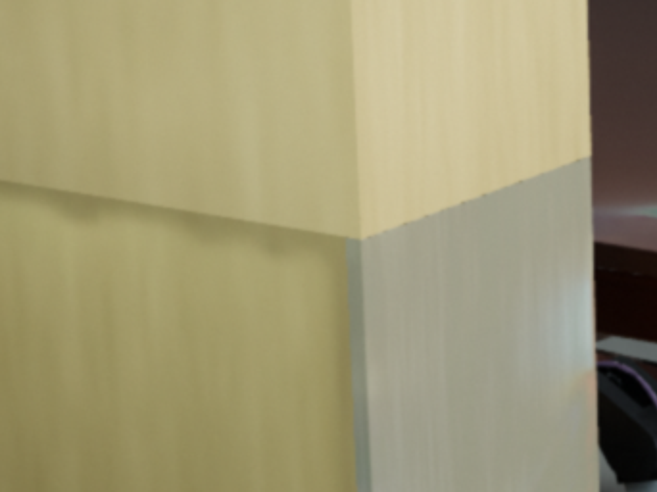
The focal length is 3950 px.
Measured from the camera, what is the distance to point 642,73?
5.788 m

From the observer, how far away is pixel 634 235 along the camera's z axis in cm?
491.3

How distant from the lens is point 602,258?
4893 millimetres

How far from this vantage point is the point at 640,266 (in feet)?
15.940
